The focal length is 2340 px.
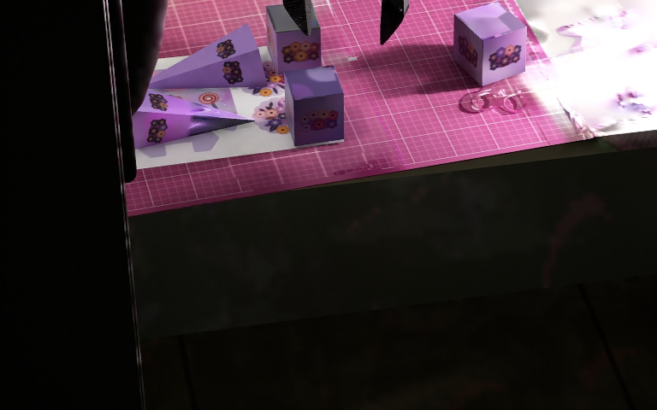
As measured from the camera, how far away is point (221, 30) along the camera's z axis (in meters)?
2.851

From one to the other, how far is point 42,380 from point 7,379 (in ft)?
0.105

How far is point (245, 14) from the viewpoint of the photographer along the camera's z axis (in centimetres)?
287.7

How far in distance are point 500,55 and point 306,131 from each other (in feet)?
0.850

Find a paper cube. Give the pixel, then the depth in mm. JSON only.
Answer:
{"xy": [486, 61], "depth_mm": 2721}

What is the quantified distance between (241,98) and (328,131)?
0.137m

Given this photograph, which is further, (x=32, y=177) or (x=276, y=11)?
(x=276, y=11)

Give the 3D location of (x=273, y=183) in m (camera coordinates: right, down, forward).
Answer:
(-0.061, -0.024, 2.600)

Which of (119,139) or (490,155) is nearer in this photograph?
(119,139)

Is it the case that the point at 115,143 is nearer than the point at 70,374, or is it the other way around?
the point at 115,143

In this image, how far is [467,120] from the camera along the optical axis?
105.83 inches

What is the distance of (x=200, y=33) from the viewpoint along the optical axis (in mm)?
2846

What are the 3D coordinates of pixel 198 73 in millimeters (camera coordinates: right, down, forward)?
(-152, -155, 2732)

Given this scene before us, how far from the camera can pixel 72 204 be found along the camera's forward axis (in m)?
2.016

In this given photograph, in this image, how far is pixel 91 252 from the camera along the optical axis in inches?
80.75

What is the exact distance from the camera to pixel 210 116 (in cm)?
266.2

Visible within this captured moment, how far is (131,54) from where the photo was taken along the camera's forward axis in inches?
83.86

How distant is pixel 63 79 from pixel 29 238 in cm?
16.8
